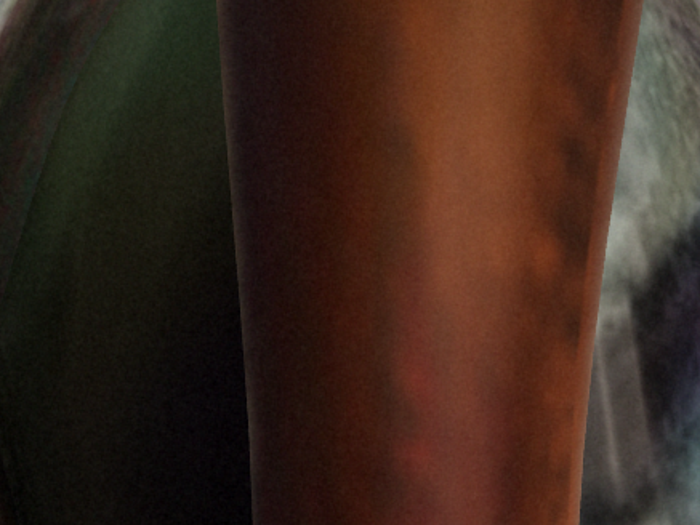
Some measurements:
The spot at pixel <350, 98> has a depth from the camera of 7.8 centimeters.
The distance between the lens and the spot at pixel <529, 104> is 7.9 centimeters.
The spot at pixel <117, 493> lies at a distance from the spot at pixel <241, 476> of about 1.9 centimeters.
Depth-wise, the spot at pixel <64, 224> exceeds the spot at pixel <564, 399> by 9.5 centimeters.
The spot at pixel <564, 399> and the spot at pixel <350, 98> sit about 2.6 centimeters from each other.
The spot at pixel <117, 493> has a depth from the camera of 17.0 centimeters.
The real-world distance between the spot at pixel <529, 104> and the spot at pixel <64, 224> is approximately 11.4 centimeters.
